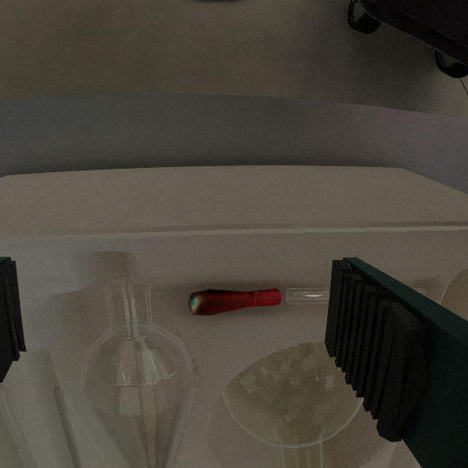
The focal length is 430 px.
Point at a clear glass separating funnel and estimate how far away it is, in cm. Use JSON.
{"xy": [130, 372], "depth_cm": 17.6}
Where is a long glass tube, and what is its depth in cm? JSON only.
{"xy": [61, 408], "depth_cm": 19.9}
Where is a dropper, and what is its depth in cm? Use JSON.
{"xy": [306, 297], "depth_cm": 18.0}
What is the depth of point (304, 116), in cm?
31.5
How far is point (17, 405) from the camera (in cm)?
20.1
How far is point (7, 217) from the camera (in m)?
0.192
